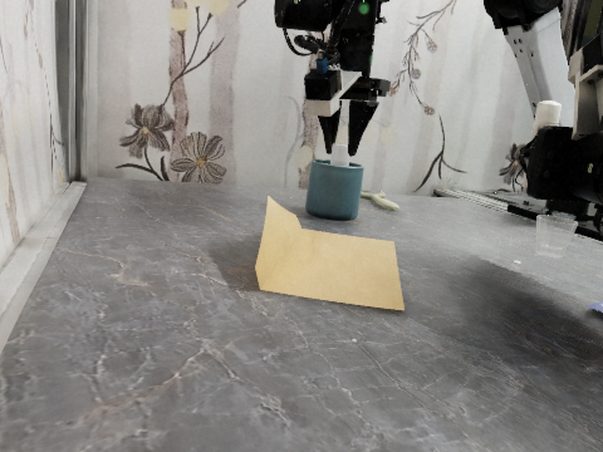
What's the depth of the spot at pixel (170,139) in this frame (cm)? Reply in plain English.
90.2 cm, roughly.

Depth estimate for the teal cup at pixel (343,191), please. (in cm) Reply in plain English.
Roughly 65.5 cm from the viewpoint.

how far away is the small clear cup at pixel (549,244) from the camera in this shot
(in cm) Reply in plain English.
It's roughly 59.3 cm from the lens.

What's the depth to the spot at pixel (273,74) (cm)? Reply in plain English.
That's 93.1 cm.

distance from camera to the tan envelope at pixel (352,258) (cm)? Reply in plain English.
Around 49.2 cm.

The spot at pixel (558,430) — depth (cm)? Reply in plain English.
It's about 24.4 cm away.

